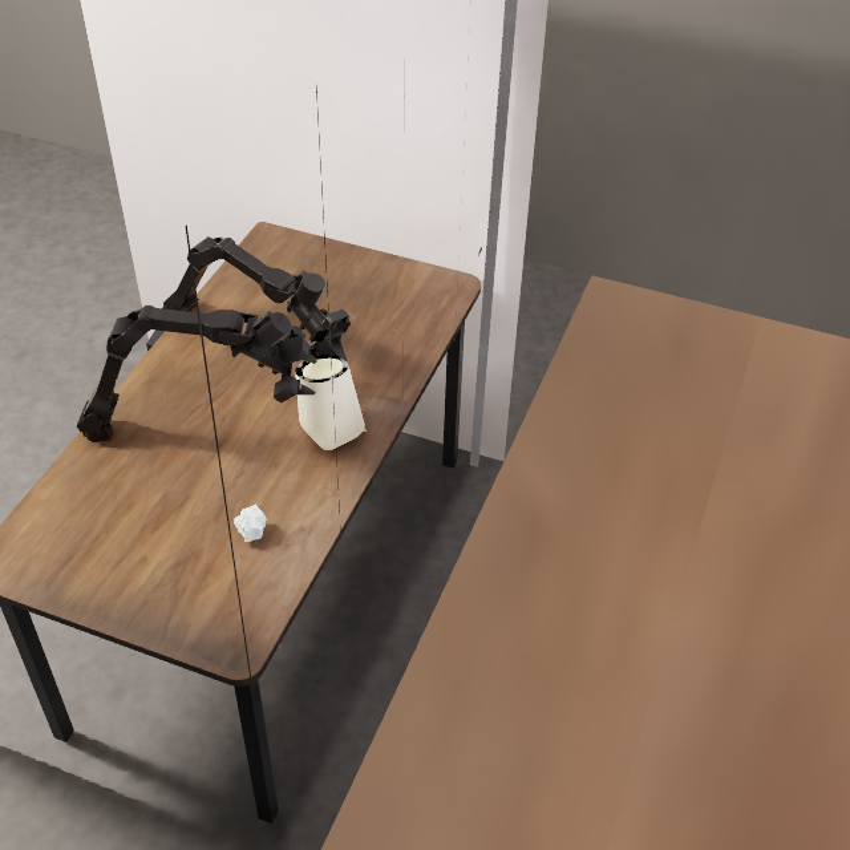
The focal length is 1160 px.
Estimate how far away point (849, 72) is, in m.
3.655
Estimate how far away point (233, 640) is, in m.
2.449
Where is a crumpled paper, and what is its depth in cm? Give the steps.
Pixel: (254, 527)
Edges: (242, 510), (261, 536)
Size in the image = √((261 - 242)² + (536 - 510)²) = 32 px
Real size ≈ 7.4 cm
Distance from the camera = focal length × real size / size in the image = 1160 × 7.4 / 32 = 268.2 cm
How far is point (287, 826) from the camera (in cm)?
293.6
